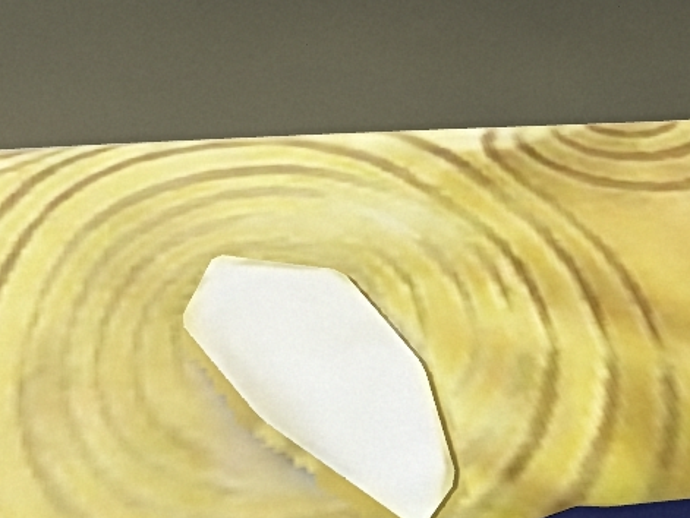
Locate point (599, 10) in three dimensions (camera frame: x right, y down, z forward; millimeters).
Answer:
(557, -537, 1787)

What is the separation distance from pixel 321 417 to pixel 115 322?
5.8 cm

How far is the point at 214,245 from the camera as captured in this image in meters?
0.194

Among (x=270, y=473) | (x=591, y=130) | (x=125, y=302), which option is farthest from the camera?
(x=591, y=130)

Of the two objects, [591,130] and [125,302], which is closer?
[125,302]

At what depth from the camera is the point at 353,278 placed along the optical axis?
0.190 metres

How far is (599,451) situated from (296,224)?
95 mm

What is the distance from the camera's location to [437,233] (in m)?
0.203

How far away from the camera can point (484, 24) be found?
1.726m

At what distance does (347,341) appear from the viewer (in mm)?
174

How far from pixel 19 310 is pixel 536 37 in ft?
5.501

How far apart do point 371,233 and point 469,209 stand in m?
0.029

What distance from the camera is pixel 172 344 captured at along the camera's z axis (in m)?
0.172

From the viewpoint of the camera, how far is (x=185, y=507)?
0.145 metres

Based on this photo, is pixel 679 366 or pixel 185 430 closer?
pixel 185 430

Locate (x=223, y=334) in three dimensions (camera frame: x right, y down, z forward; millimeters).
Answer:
(-30, 18, 172)

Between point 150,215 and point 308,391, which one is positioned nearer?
point 308,391

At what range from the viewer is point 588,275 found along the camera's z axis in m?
0.197

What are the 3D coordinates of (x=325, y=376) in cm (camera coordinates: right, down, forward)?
(-0.5, 2.8, 16.7)

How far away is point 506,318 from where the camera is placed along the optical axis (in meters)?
0.185

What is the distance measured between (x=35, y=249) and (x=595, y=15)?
1785mm

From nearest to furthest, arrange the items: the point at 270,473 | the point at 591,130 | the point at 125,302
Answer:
the point at 270,473
the point at 125,302
the point at 591,130

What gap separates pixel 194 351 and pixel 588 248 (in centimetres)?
10.8
